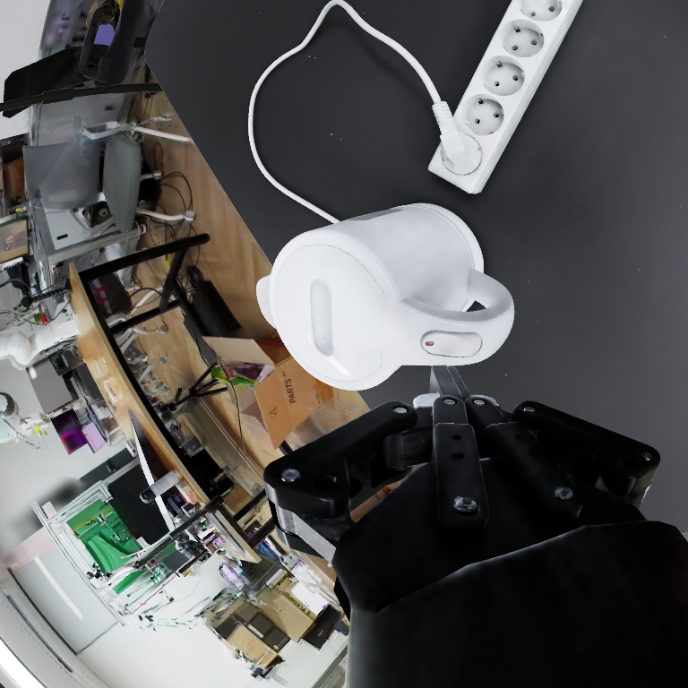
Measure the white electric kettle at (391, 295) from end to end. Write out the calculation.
Real span: about 18.9 cm
Edges: (272, 325), (482, 273)
Span in the image = sqrt((482 - 272)^2 + (325 - 273)^2) = 216 px
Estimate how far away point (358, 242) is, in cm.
21.2
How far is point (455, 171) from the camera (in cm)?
28.0
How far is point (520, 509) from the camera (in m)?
0.075
